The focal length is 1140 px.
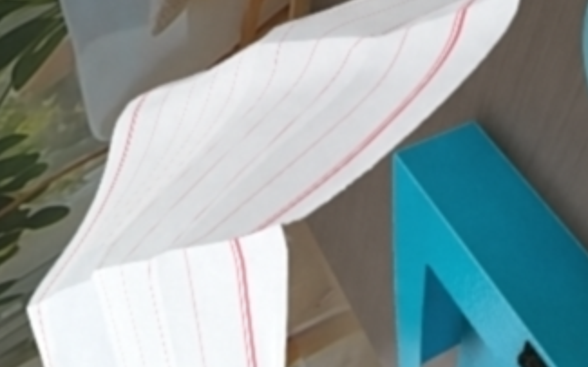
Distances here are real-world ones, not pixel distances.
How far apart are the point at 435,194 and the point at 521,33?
0.365 ft

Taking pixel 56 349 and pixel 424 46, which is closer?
pixel 424 46

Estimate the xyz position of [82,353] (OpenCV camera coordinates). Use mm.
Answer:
(-48, 38, 263)

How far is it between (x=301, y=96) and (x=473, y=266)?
1.390 feet

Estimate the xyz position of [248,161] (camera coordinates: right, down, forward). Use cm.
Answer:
(-0.8, -0.4, 21.3)

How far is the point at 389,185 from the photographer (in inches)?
35.46

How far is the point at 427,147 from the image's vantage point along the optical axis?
27.10 inches

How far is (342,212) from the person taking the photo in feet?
3.457

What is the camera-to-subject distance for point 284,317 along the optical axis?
0.156 metres

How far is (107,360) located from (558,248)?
42.8 centimetres

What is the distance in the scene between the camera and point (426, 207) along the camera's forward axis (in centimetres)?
66.9

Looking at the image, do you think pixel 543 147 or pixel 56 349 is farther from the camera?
pixel 543 147

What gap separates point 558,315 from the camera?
0.600 metres

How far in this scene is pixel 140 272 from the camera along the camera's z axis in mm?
206

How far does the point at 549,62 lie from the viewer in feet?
1.936

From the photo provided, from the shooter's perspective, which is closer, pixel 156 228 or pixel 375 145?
pixel 375 145

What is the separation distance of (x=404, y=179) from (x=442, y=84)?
0.505 meters

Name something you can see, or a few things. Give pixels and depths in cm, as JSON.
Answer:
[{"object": "white document sheet", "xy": [140, 270], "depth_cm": 20.6}, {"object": "blue file box", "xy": [493, 226], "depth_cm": 64.3}]
